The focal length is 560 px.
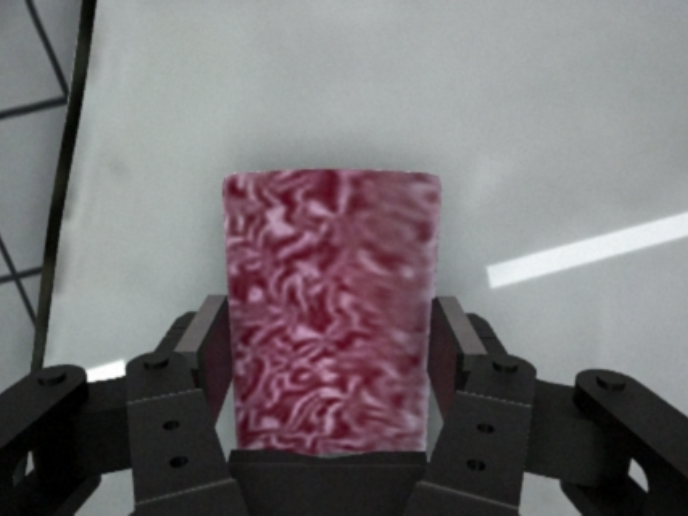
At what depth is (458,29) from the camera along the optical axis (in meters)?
0.154

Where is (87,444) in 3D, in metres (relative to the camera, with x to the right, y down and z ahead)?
(-0.049, 0.035, 0.104)

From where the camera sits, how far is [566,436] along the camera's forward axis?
0.105 meters

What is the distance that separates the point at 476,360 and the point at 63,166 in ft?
0.416

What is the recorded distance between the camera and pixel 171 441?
0.079 m

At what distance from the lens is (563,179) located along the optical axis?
0.549 feet

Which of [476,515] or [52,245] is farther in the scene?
[52,245]

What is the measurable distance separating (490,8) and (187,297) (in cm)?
12.1

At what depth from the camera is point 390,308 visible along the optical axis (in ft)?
0.503

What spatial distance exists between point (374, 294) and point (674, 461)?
0.082m

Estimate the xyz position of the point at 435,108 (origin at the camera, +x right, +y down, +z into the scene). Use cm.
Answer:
(2.6, -4.3, 16.0)

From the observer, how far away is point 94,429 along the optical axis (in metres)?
0.104

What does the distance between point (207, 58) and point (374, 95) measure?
4.8 centimetres

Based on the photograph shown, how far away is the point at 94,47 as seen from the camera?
151 millimetres

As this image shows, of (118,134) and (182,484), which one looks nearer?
(182,484)

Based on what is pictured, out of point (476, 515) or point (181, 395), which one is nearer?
point (476, 515)

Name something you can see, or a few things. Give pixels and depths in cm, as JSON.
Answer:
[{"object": "pink marbled block", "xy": [324, 321], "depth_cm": 15.7}]

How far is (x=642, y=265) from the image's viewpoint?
0.176m
